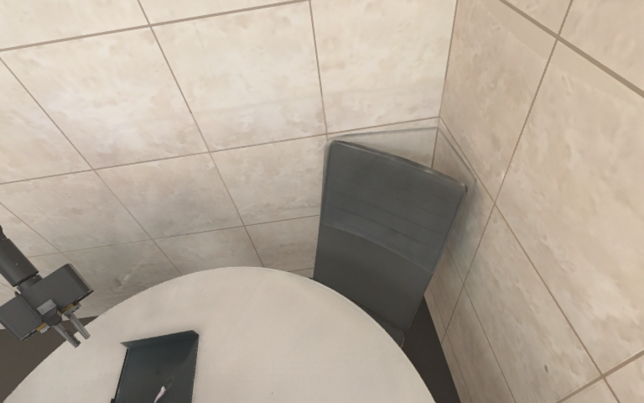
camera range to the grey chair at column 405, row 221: 96 cm
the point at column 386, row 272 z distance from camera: 105 cm
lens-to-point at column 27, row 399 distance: 77 cm
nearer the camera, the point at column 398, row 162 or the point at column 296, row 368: the point at column 296, row 368
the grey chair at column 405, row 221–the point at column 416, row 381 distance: 42 cm
